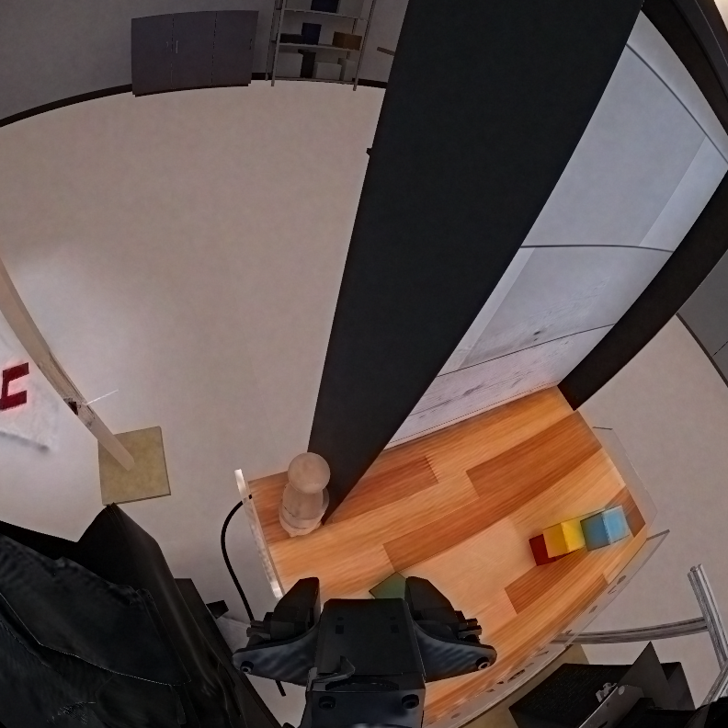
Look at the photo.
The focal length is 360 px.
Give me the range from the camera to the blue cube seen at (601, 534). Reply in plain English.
Somewhere near 22.5 cm.
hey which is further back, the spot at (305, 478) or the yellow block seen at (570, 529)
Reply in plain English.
The yellow block seen at (570, 529), it's more distant.
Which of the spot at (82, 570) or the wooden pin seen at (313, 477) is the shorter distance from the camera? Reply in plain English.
The wooden pin seen at (313, 477) is nearer.
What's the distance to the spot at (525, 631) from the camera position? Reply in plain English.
It's about 24.0 cm away.
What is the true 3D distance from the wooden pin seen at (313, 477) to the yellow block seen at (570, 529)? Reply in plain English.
It comes to 23.6 cm.
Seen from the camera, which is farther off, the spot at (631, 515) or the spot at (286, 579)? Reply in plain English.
The spot at (631, 515), by depth.
